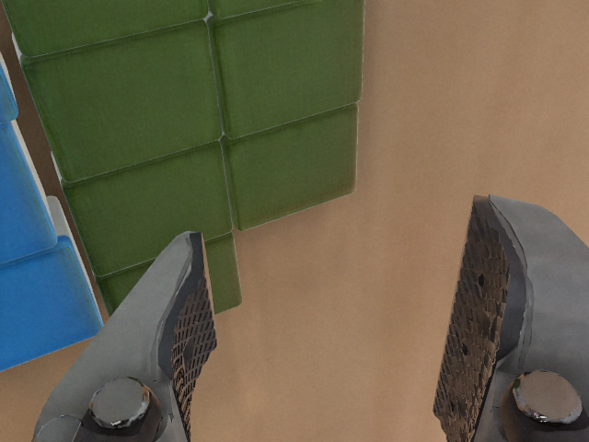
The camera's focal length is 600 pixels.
the green row tile located at (138, 195) z-depth (mm): 137
camera proximity the spot at pixel (334, 68) vs the spot at pixel (482, 222): spot at pixel (482, 222)
nearest to cam (the spot at pixel (317, 87)|the spot at pixel (489, 272)): spot at pixel (489, 272)
more distant of the spot at pixel (42, 240) / the spot at pixel (511, 220): spot at pixel (42, 240)
d(the spot at pixel (167, 23), the green row tile located at (138, 195)) (mm): 40
